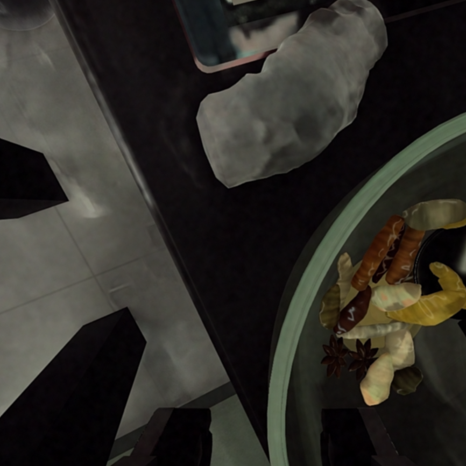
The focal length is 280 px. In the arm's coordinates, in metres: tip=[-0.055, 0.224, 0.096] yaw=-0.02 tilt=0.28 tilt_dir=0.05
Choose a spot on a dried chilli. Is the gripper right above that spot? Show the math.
Dried chilli: at (347, 315)
Where the gripper would land: (229, 315)
Offset right in the picture ≈ 0.071 m
Offset up in the picture ≈ -0.003 m
Picture right, in the arm's axes = (cos(yaw), sin(yaw)) = (cos(-0.02), sin(-0.02)) = (1.000, -0.020)
Picture up, in the arm's axes = (-sin(yaw), cos(yaw)) = (0.020, 1.000)
Move = offset right * picture right + offset up * picture up = 0.071 * (1.000, -0.020) + (-0.003) * (0.020, 1.000) = (0.071, -0.004) m
Goal = tip + move = (-0.055, 0.224) + (0.071, -0.004) = (0.016, 0.220) m
Distance to move = sqrt(0.071^2 + (-0.004)^2) = 0.071 m
Lined up (within 0.02 m)? 0.071 >= 0.02, so no
